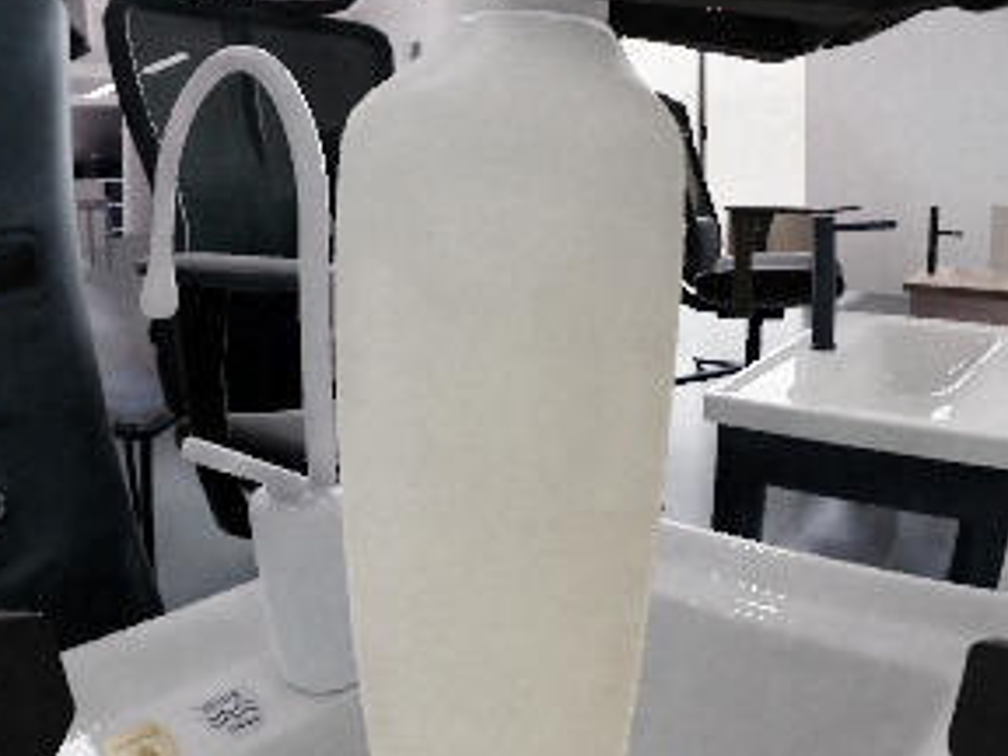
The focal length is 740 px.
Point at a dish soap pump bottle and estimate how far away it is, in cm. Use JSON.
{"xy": [491, 743], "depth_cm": 14.5}
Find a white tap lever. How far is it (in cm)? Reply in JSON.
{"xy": [274, 477], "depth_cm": 33.5}
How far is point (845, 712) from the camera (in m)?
0.382
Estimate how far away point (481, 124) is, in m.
0.126
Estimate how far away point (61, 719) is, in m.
0.060
